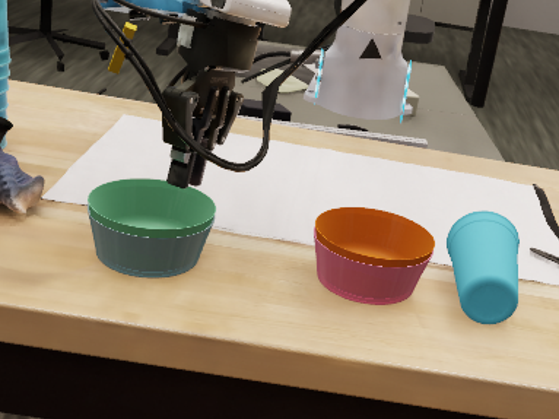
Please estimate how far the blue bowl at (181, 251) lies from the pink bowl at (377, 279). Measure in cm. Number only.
18.3
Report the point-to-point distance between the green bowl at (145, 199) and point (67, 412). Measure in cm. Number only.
22.2
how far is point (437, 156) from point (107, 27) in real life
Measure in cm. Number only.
63.6
